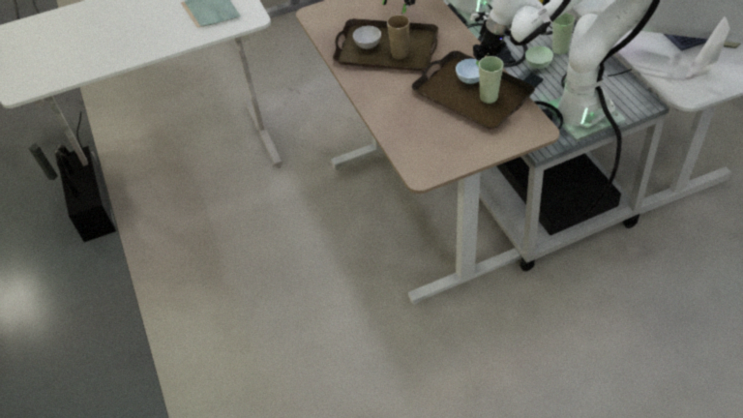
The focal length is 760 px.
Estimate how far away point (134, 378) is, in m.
3.195
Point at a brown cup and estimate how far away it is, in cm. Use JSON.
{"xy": [401, 25], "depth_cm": 297.1}
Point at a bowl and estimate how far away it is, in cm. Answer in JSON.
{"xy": [361, 34], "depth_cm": 309.4}
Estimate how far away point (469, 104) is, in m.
2.817
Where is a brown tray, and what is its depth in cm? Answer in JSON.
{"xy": [490, 114], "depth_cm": 277.6}
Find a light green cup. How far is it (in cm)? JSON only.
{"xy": [488, 76], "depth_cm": 270.6}
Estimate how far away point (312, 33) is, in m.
3.174
